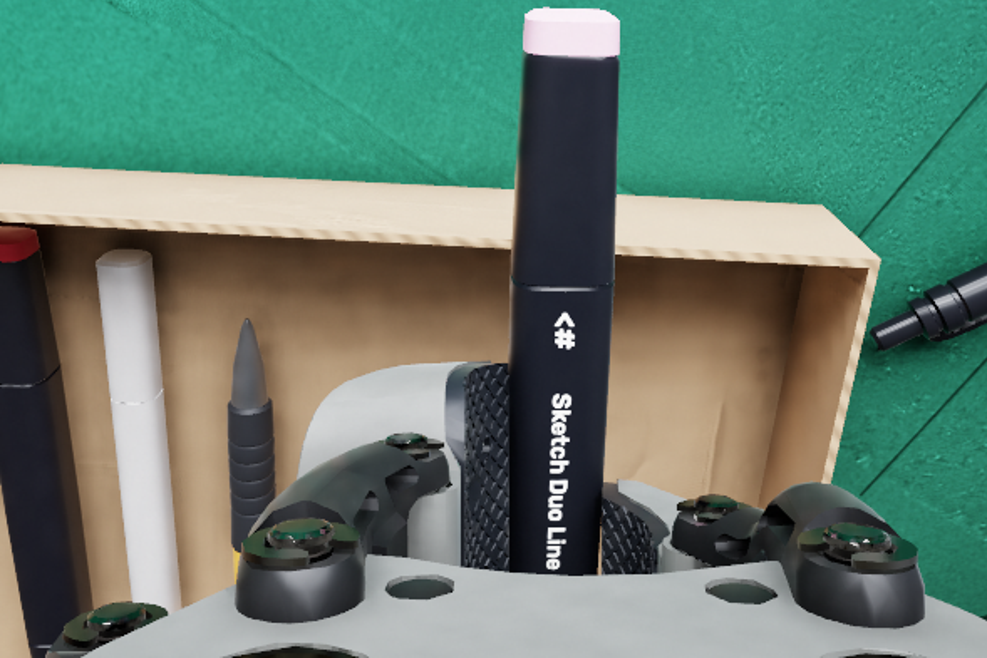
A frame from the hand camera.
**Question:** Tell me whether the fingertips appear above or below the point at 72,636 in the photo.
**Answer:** Above.

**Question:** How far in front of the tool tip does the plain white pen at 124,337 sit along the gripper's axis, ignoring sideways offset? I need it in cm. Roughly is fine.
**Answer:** 7 cm.

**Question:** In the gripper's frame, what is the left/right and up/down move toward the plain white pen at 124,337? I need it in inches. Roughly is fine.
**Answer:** 4 in left, 1 in up.

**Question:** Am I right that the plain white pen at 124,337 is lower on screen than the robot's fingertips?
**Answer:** No.

